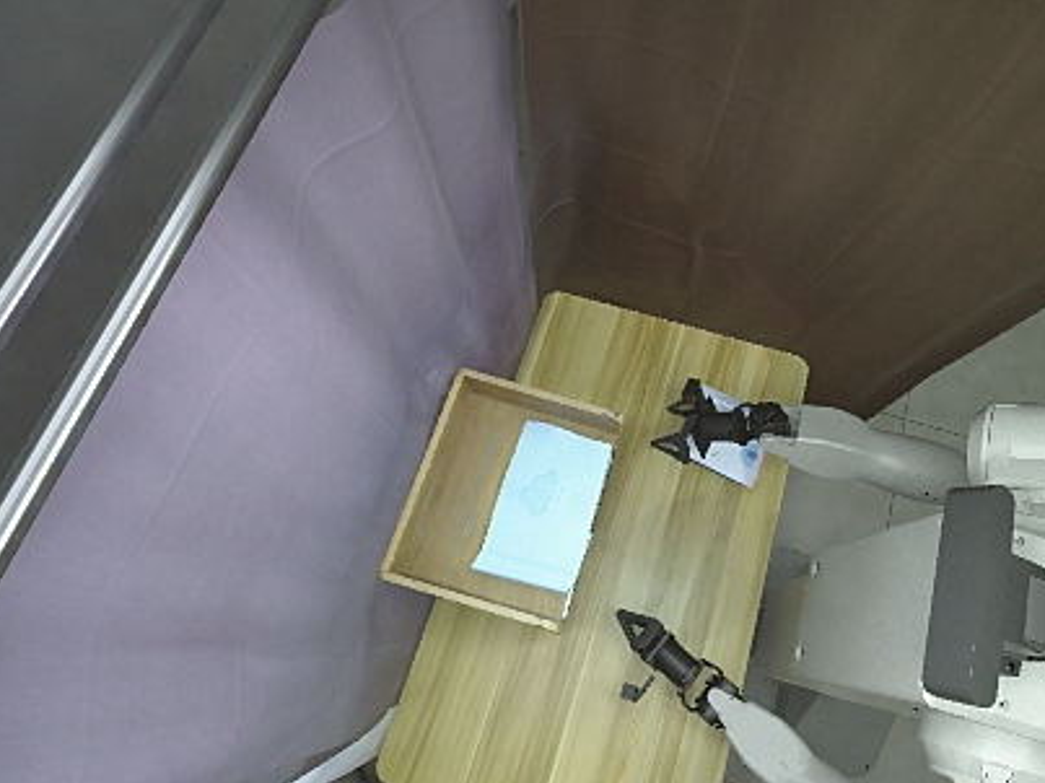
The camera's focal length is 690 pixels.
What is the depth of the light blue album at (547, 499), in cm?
105.9
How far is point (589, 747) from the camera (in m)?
1.273
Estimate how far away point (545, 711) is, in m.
1.290
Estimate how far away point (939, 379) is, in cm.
234.2
